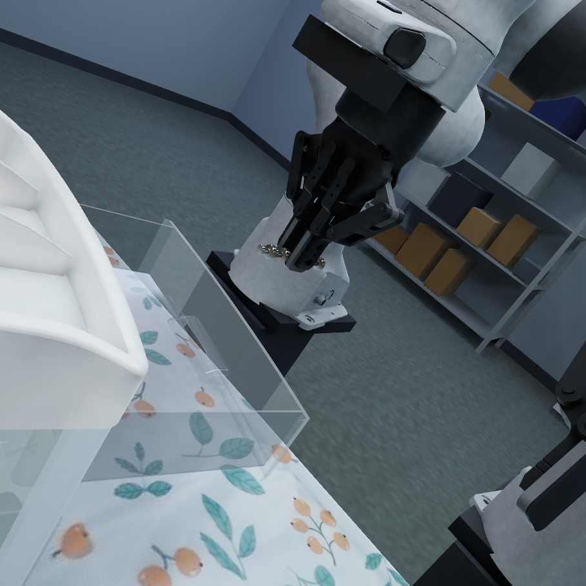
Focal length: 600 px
For this image, is the camera closer to the point at (15, 362) or not, when compared with the point at (98, 252)? Format: JSON
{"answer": true}
Is the point at (377, 23) further away from the camera than the point at (323, 177)? Format: JSON
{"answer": false}
Which one is farther, camera-wise: the point at (242, 295) or the point at (449, 94)? Format: JSON
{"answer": "point at (242, 295)"}
If I'm looking through this camera, how far away is the point at (4, 144)? Give it in inches. Format: JSON
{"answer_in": 14.3}
What distance separates the point at (98, 252) from the point at (15, 362)? Give it in inches. Format: JSON
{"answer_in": 4.1}
